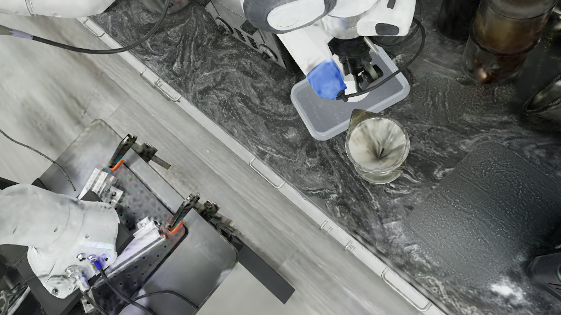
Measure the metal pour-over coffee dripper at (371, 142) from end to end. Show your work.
Real size ≈ 11.0 cm
Edge pixels: (346, 136), (408, 151)
Size in the image = √((408 − 346)² + (151 − 136)²) = 64 px
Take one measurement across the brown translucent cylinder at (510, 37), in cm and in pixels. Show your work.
Real size ≈ 11.2 cm
Edge pixels: (471, 19), (533, 48)
Size in the image = √((533 − 471)² + (48 − 19)²) = 68 px
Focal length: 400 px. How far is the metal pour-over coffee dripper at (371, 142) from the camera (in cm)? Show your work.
Distance = focal length × real size ÷ size in the image = 400 × 11.0 ÷ 64 = 68.8 cm
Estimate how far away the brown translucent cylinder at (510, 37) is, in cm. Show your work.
Distance = focal length × real size ÷ size in the image = 400 × 11.2 ÷ 68 = 65.9 cm
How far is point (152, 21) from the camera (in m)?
1.046
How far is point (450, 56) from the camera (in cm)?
80.6
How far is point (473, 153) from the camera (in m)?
0.730
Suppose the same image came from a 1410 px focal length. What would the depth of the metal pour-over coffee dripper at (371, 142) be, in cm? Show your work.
Distance = focal length × real size ÷ size in the image = 1410 × 11.0 ÷ 64 = 242.3 cm
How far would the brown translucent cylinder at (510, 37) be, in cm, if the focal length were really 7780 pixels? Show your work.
Distance = focal length × real size ÷ size in the image = 7780 × 11.2 ÷ 68 = 1281.4 cm
